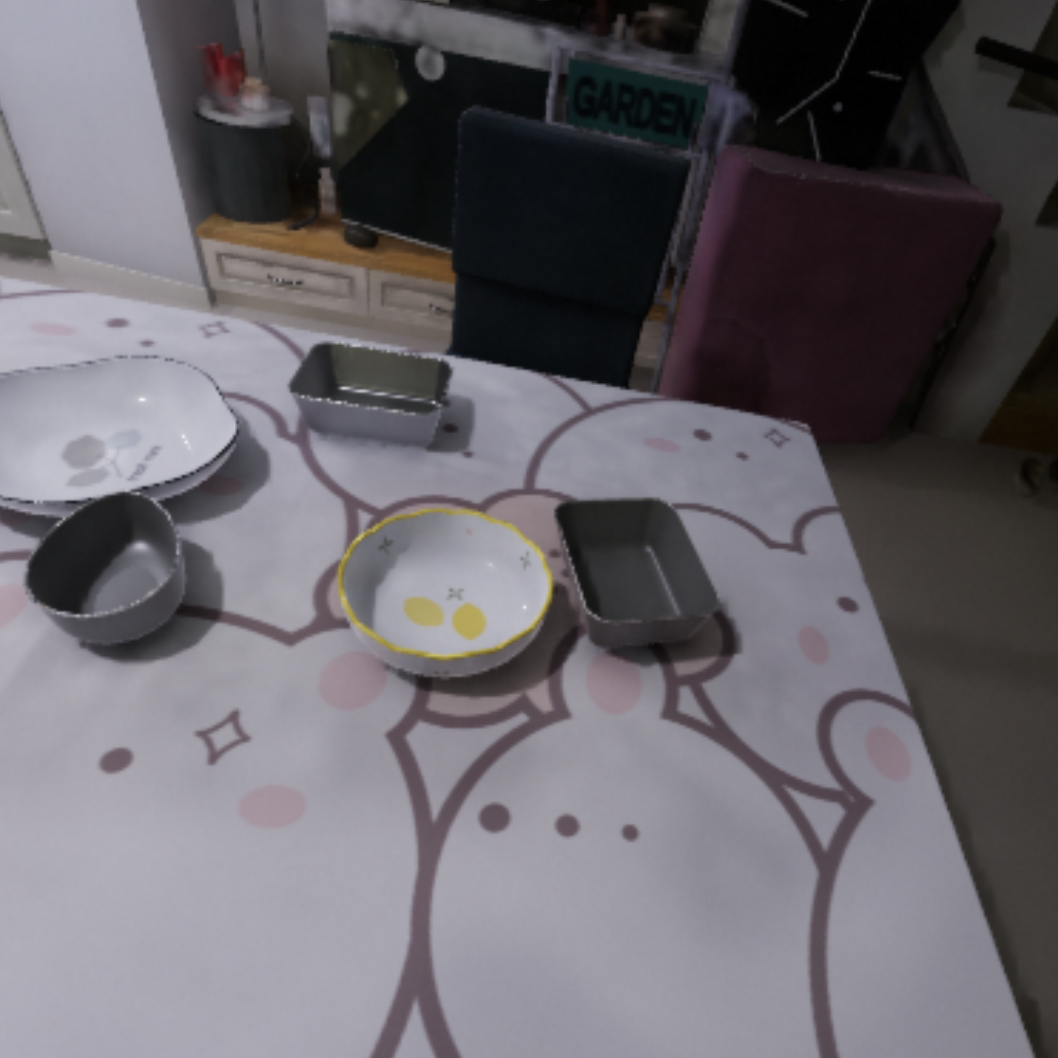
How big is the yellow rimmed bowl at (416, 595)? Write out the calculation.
Physical size ≈ 14.3 cm
Edges: (339, 592), (551, 592)
Apparent size = 551 - 339 = 212 px
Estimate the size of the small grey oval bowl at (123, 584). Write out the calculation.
Physical size ≈ 10.2 cm
Edges: (57, 626), (169, 514)
Apparent size = √((169 - 57)² + (626 - 514)²) = 158 px
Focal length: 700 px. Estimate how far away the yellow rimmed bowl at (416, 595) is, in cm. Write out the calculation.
Distance from the camera = focal length × physical size / apparent size = 700 × 14.3 / 212 = 47.2 cm
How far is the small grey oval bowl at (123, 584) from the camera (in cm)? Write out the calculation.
Distance from the camera = focal length × physical size / apparent size = 700 × 10.2 / 158 = 45.2 cm
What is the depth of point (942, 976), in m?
0.389
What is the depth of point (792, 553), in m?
0.627
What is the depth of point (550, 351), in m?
1.339
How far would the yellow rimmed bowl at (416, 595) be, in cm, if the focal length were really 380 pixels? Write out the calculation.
Distance from the camera = focal length × physical size / apparent size = 380 × 14.3 / 212 = 25.6 cm
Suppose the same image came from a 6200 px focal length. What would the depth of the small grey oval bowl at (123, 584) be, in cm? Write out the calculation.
Distance from the camera = focal length × physical size / apparent size = 6200 × 10.2 / 158 = 400.3 cm
